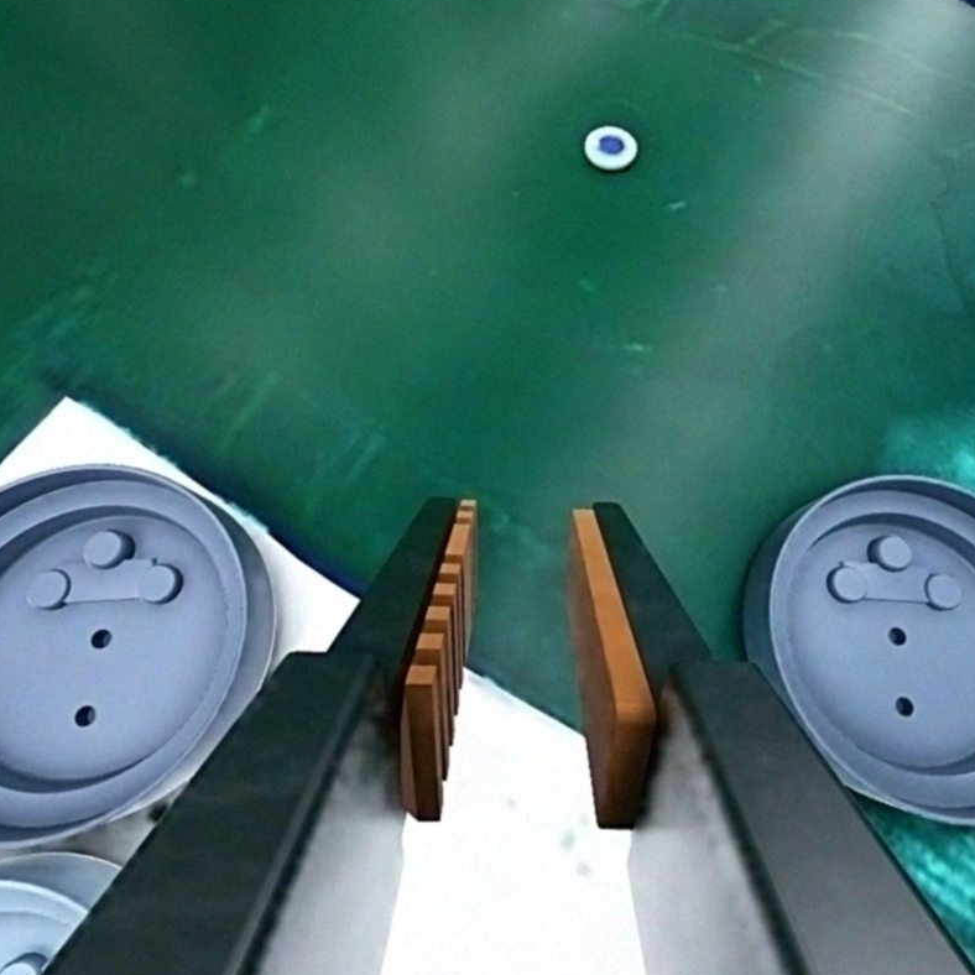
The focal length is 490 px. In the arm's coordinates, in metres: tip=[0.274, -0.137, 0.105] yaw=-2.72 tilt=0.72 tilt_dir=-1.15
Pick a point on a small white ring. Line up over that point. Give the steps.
Small white ring: pixel (600, 142)
Going straight down, the gripper lands at: (519, 582)
Offset right in the picture ≈ 0.019 m
Offset up in the picture ≈ 0.125 m
Picture right, in the arm's axes = (cos(yaw), sin(yaw)) = (cos(-2.72), sin(-2.72)) = (-0.912, -0.409)
Picture up, in the arm's axes = (-sin(yaw), cos(yaw)) = (0.409, -0.912)
Move = offset right × picture right + offset up × picture up = 0.019 × (-0.912, -0.409) + 0.125 × (0.409, -0.912) = (0.034, -0.122) m
Target = tip + move = (0.274, -0.137) + (0.034, -0.122) = (0.308, -0.259) m
Length of the move = √(0.034² + (-0.122)²) = 0.127 m
Lined up before the move (within 0.02 m)? 0.127 ≥ 0.02, so no
